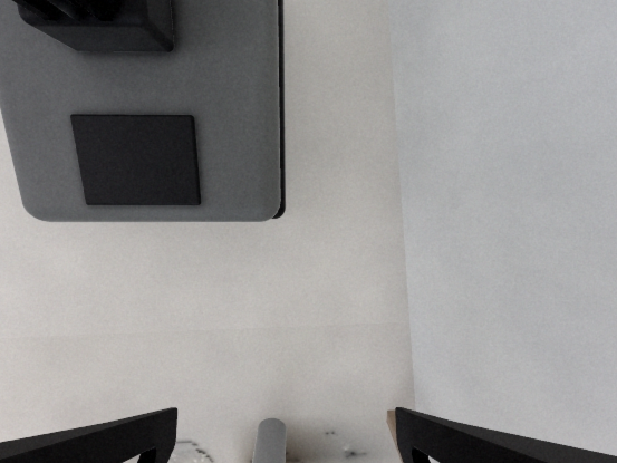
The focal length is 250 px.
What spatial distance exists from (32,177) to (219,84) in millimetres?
362

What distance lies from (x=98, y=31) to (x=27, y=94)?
0.192 metres

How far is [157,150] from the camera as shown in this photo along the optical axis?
1.334 feet

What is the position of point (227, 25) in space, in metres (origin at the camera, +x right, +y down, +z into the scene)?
(-0.128, -0.322, 0.376)

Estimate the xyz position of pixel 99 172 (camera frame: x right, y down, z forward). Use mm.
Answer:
(-355, -102, 410)

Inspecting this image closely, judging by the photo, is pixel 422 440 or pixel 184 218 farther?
pixel 184 218

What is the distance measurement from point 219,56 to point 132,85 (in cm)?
14.9

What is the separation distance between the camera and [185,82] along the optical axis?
39.1 cm

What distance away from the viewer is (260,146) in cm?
42.2

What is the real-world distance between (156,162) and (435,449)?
18.96 inches

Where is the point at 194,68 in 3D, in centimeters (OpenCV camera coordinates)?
(-18.3, -26.2, 38.7)

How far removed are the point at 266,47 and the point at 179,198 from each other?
0.287m

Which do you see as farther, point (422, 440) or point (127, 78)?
point (127, 78)

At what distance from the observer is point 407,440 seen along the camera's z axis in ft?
0.309

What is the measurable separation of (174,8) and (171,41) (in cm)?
5.4

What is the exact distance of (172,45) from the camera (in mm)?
369

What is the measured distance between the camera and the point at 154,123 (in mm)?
397

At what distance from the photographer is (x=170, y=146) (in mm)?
407

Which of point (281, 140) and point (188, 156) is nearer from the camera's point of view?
point (188, 156)

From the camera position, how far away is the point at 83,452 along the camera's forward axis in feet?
0.195

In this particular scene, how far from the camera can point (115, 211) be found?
43.6 centimetres
